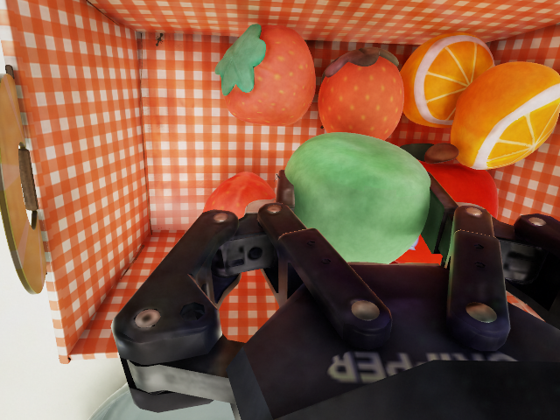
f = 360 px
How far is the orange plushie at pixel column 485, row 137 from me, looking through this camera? Approx. 180 mm
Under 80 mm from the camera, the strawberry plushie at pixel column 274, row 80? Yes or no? No
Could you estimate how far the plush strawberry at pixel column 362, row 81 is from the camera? Approx. 192 mm
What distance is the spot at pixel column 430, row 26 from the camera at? Approx. 196 mm
